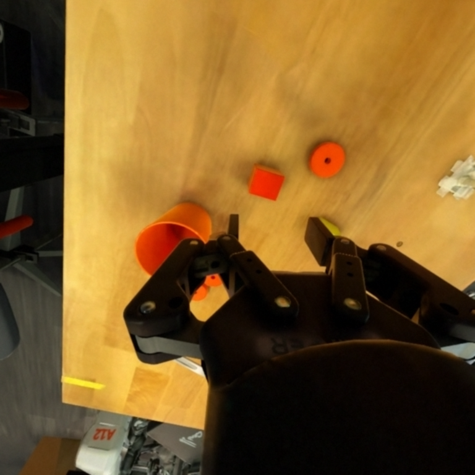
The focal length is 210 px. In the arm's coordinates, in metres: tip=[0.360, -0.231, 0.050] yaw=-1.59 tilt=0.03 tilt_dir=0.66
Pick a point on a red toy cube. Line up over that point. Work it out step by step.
Red toy cube: pixel (268, 184)
Where the gripper would land: (263, 197)
Error right in the picture ~ 0.004 m
Error up in the picture ~ 0.015 m
Picture right, in the arm's axes = (cos(yaw), sin(yaw)) = (cos(-1.59), sin(-1.59)) = (-0.019, -1.000)
Picture up, in the arm's axes = (-sin(yaw), cos(yaw)) = (1.000, -0.019)
Move = error right * picture right + error up * picture up = 0.004 * (-0.019, -1.000) + 0.015 * (1.000, -0.019) = (0.015, -0.004) m
Goal = tip + move = (0.360, -0.231) + (0.015, -0.004) = (0.375, -0.235) m
Length of the move = sqrt(0.015**2 + (-0.004)**2) = 0.016 m
Lined up already (within 0.02 m)? 0.016 < 0.02, so yes
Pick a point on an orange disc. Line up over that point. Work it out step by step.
Orange disc: pixel (326, 171)
Where the gripper would land: (263, 197)
Error right in the picture ~ 0.073 m
Error up in the picture ~ 0.026 m
Picture right, in the arm's axes = (cos(yaw), sin(yaw)) = (cos(-1.59), sin(-1.59)) = (-0.019, -1.000)
Picture up, in the arm's axes = (-sin(yaw), cos(yaw)) = (1.000, -0.019)
Move = error right * picture right + error up * picture up = 0.073 * (-0.019, -1.000) + 0.026 * (1.000, -0.019) = (0.025, -0.073) m
Goal = tip + move = (0.360, -0.231) + (0.025, -0.073) = (0.385, -0.304) m
Length of the move = sqrt(0.025**2 + (-0.073)**2) = 0.077 m
Lined up already (within 0.02 m)? 0.077 >= 0.02, so no
